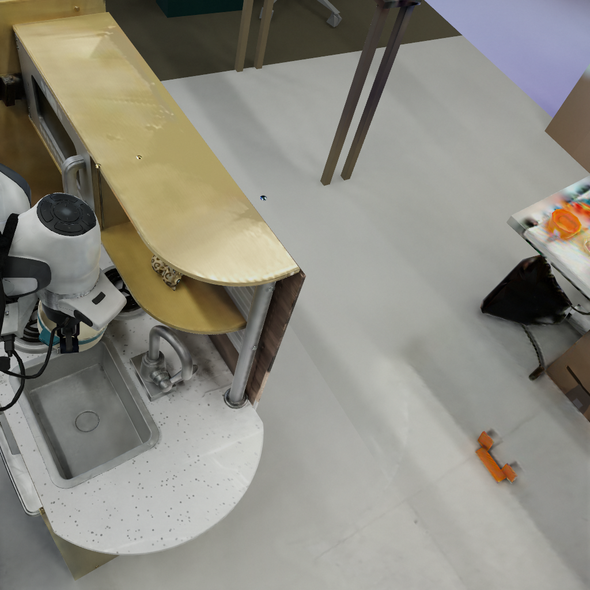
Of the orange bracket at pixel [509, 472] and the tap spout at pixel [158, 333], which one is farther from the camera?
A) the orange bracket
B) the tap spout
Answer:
A) the orange bracket
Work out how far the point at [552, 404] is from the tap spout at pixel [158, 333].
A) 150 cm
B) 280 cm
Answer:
A) 150 cm
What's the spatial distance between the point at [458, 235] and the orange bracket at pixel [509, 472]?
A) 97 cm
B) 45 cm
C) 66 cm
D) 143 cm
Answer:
A) 97 cm
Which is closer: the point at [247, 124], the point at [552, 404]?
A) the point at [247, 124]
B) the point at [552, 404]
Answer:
B) the point at [552, 404]
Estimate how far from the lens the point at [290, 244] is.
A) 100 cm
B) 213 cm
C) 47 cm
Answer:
B) 213 cm
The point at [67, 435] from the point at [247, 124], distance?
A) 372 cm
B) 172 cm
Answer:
B) 172 cm
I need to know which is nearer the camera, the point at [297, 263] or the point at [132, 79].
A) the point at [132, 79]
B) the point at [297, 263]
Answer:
A) the point at [132, 79]
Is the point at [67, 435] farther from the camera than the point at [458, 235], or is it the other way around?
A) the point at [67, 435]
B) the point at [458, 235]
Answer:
B) the point at [458, 235]
